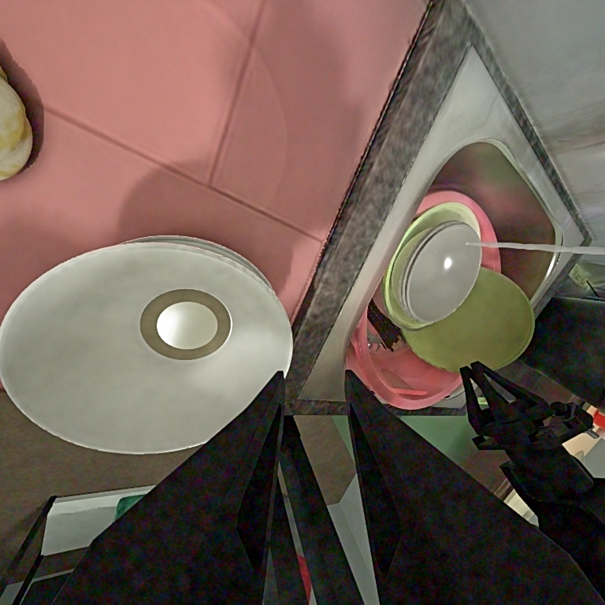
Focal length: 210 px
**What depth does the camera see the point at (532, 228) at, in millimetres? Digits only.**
351

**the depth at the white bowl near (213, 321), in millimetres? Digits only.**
161

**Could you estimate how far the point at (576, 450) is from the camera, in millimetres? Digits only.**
825

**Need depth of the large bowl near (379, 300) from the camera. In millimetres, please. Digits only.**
345

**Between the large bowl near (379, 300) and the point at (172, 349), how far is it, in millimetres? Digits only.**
296

